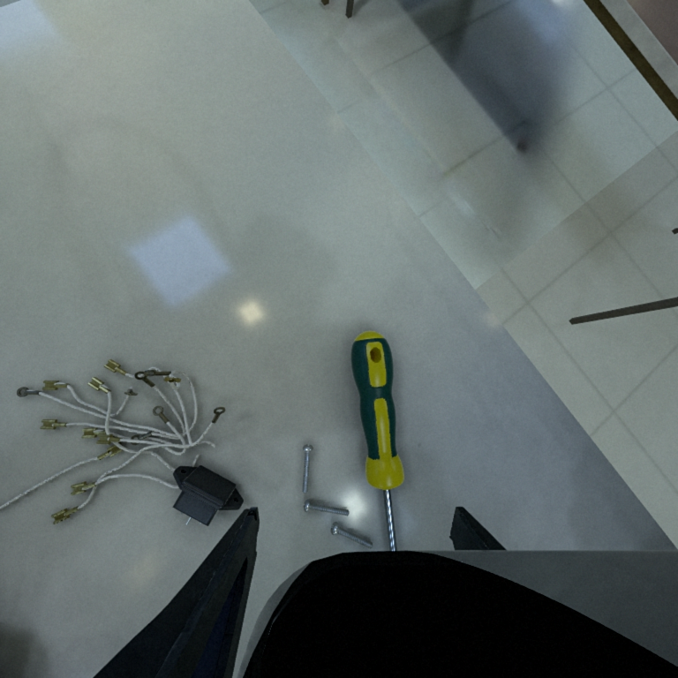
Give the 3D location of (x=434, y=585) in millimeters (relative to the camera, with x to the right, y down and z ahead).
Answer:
(5, 13, 13)

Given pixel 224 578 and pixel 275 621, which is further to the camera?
pixel 224 578

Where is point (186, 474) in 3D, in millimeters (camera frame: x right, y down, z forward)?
(-101, 90, 160)

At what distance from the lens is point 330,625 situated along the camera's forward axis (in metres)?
0.01

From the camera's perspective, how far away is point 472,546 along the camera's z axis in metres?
0.08

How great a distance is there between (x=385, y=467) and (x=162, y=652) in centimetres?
13.2

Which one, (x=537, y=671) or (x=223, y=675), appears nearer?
(x=537, y=671)

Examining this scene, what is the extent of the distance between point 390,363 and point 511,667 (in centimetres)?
16.0

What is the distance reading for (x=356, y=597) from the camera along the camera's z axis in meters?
0.01

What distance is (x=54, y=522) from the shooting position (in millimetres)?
157

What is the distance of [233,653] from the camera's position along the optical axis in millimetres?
75

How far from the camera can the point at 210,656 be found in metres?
0.07

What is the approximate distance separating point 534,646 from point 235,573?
0.313ft

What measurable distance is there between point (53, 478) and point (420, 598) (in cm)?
25.6

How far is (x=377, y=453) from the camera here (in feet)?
0.55

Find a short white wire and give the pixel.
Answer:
(218, 413)

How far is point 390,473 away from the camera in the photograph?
0.16 meters

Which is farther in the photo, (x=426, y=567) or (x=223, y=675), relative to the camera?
(x=223, y=675)
